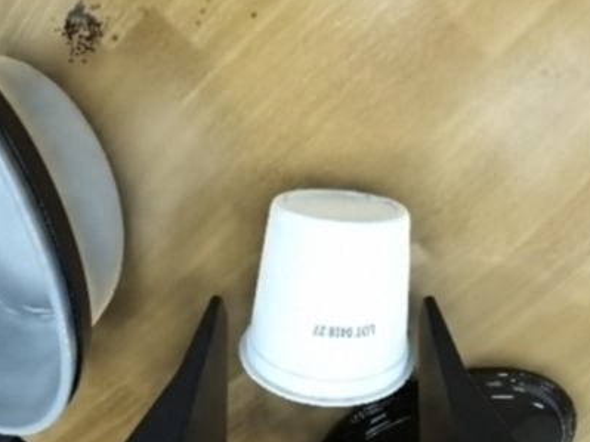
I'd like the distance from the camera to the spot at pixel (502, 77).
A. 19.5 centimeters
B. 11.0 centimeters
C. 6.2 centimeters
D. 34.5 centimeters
B. 11.0 centimeters

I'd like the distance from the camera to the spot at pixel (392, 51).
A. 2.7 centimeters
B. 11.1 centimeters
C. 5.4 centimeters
B. 11.1 centimeters

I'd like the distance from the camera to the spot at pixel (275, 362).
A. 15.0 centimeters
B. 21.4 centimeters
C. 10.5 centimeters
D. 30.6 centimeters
C. 10.5 centimeters

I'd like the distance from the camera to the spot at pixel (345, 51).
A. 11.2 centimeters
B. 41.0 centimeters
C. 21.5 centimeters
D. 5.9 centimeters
A. 11.2 centimeters

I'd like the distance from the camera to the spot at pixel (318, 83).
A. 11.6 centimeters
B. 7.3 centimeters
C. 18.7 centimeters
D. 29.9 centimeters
A. 11.6 centimeters

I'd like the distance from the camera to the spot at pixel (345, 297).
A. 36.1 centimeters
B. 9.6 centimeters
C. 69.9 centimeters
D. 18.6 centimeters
B. 9.6 centimeters

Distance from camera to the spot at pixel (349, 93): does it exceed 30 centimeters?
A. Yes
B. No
B. No

